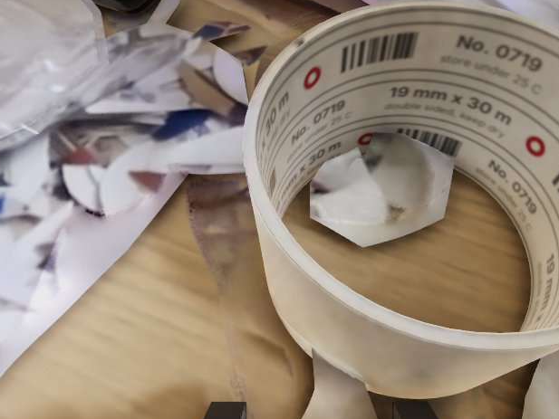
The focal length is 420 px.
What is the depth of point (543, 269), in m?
0.123
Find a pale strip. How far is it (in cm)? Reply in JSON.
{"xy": [341, 406], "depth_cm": 10.1}
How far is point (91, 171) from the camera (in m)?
0.142
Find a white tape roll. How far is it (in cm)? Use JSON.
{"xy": [415, 64], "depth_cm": 12.0}
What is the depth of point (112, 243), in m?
0.133
